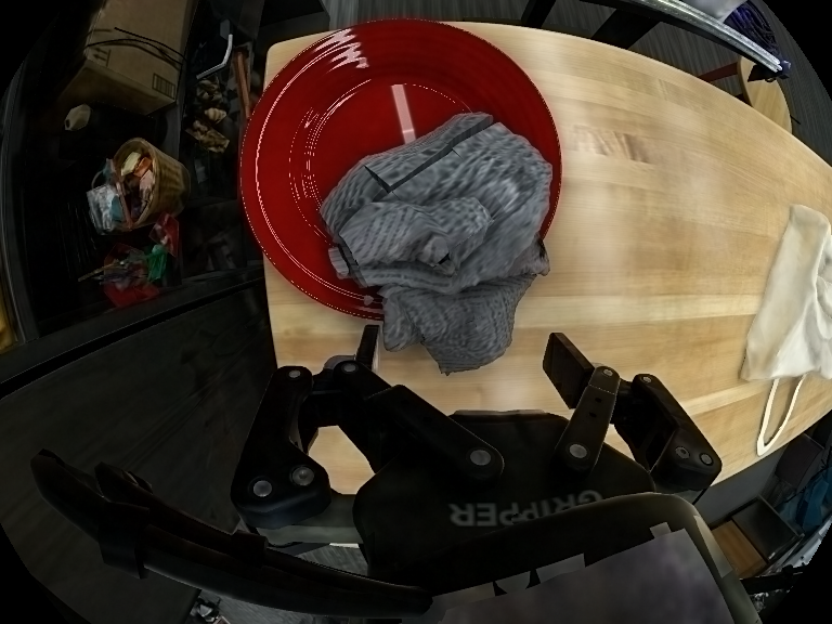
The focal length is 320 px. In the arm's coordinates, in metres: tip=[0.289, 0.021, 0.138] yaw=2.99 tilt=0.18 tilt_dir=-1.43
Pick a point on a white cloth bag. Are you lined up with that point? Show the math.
White cloth bag: pixel (778, 345)
Where the gripper would land: (456, 314)
Gap right in the image: about 0.442 m
Gap up in the image: about -0.017 m
Image right, in the arm's axes = (cos(yaw), sin(yaw)) = (cos(2.99), sin(2.99)) = (-0.989, 0.151)
Image up, in the arm's axes = (-sin(yaw), cos(yaw)) = (-0.151, -0.989)
Move = gap right * image right + gap up * image up = 0.442 * (-0.989, 0.151) + (-0.017) * (-0.151, -0.989) = (-0.435, 0.084) m
New position = tip + move = (0.289, 0.021) + (-0.435, 0.084) = (-0.146, 0.105) m
Distance to move = sqrt((-0.435)^2 + 0.084^2) = 0.443 m
Lined up (within 0.02 m)? 0.443 >= 0.02, so no
